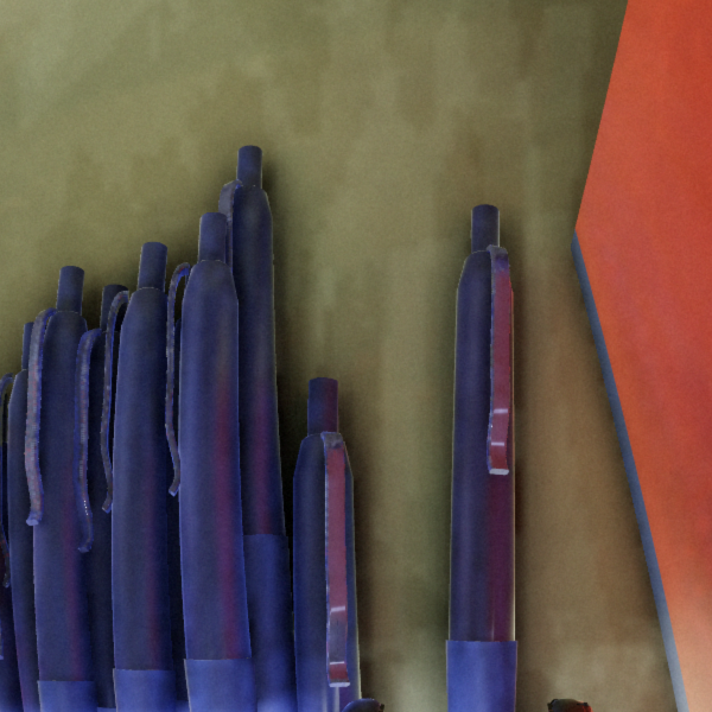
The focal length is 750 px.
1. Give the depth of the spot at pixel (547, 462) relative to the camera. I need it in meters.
Approximately 0.14 meters.
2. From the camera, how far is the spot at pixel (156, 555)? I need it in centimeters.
It's 13 centimeters away.
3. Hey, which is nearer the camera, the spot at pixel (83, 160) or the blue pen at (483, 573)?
The blue pen at (483, 573) is closest.
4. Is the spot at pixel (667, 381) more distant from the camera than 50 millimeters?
Yes
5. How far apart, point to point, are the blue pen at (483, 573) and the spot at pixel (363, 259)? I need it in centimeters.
About 7 centimeters.
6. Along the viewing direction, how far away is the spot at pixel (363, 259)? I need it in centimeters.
The depth is 16 centimeters.
